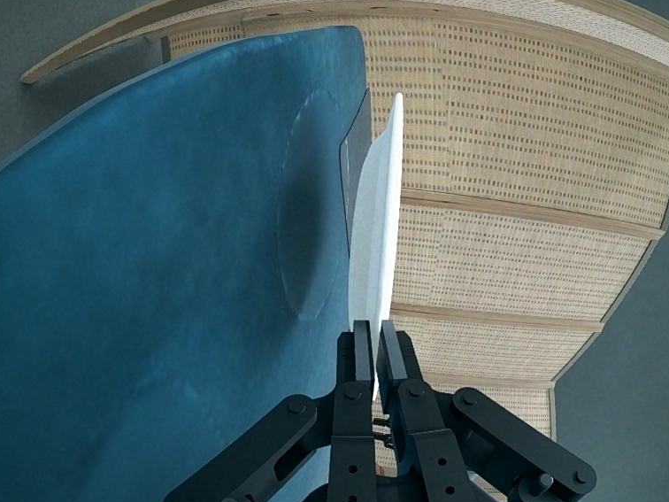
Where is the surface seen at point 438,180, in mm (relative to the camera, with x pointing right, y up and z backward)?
(280, 190, -837)

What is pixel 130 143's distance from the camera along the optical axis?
0.282 ft

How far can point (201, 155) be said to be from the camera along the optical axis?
0.12m

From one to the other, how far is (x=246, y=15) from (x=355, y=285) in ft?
2.86

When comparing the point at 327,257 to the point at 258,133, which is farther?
the point at 327,257

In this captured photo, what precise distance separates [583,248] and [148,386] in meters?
1.14

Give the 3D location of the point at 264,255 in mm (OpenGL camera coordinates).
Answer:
(-43, -3, -197)

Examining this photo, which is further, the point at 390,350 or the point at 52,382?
the point at 390,350

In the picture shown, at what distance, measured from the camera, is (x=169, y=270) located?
11.4 cm

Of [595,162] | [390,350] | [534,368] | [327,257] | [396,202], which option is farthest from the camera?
[534,368]

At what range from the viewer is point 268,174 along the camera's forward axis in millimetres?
189

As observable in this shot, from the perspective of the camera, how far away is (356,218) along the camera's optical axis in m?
0.17

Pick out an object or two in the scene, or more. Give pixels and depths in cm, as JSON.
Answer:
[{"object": "white round plate", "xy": [365, 282], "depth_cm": 15.0}]

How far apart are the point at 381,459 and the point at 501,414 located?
146.7 cm

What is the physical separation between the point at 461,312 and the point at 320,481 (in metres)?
0.86

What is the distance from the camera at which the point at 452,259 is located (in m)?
1.01

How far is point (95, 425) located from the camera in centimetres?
7.5

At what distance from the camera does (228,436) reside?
6.48 inches
